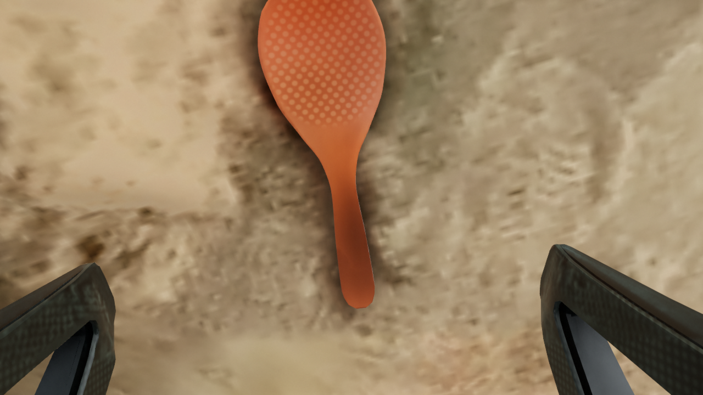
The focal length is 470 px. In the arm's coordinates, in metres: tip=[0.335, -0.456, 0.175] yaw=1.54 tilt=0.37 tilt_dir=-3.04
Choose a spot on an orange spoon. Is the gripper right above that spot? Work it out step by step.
Orange spoon: at (316, 73)
Spot straight below the gripper: (344, 148)
Offset right in the picture ≈ -0.016 m
Offset up in the picture ≈ 0.048 m
Picture right, in the arm's axes = (cos(yaw), sin(yaw)) = (cos(1.54), sin(1.54)) = (0.031, 1.000)
Picture up, in the arm's axes = (-sin(yaw), cos(yaw)) = (-1.000, 0.031)
Move = offset right × picture right + offset up × picture up = -0.016 × (0.031, 1.000) + 0.048 × (-1.000, 0.031) = (-0.048, -0.015) m
New position = tip + move = (0.335, -0.456) + (-0.048, -0.015) = (0.287, -0.471) m
Distance to move = √((-0.048)² + (-0.015)²) = 0.050 m
Lined up (within 0.02 m)? 0.050 ≥ 0.02, so no
